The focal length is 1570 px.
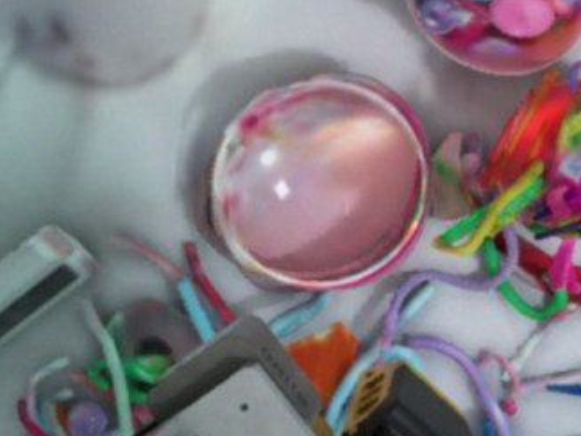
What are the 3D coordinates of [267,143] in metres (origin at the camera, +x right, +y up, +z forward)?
(-0.011, 0.037, 0.788)

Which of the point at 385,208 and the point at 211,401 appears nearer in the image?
the point at 211,401

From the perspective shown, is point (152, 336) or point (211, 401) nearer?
point (211, 401)

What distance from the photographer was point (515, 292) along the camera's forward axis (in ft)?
2.568

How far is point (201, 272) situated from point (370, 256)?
0.094 meters

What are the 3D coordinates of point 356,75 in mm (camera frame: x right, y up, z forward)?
(32, 68, 760)

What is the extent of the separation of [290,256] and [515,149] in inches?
5.38

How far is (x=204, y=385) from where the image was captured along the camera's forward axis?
1.634 ft

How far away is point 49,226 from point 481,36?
23.1 centimetres

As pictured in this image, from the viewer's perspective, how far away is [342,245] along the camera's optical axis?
2.614ft

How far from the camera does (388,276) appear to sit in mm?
764

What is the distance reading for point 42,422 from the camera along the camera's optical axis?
816 millimetres

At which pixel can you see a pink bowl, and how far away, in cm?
(294,208), 80.0 cm

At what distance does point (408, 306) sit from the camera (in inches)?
30.99

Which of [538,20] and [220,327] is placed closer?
[538,20]

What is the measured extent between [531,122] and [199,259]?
192mm

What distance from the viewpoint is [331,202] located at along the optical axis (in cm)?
80.0

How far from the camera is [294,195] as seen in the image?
79.9 centimetres
